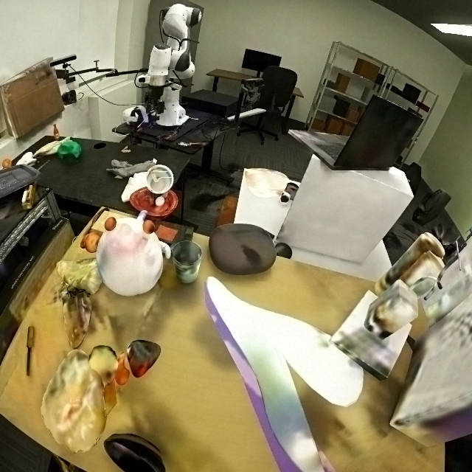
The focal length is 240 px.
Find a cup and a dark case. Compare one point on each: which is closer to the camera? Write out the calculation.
Cup: pixel (184, 268), depth ≈ 58.9 cm
Dark case: pixel (251, 255), depth ≈ 68.1 cm
Compare the depths: 58.9 < 68.1
Closer to the camera: cup
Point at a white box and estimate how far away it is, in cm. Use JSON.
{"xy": [324, 218], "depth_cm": 85.8}
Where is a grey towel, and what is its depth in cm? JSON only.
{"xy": [120, 169], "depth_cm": 93.7}
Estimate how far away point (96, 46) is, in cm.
168.1
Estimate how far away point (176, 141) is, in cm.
123.5
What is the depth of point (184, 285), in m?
0.652
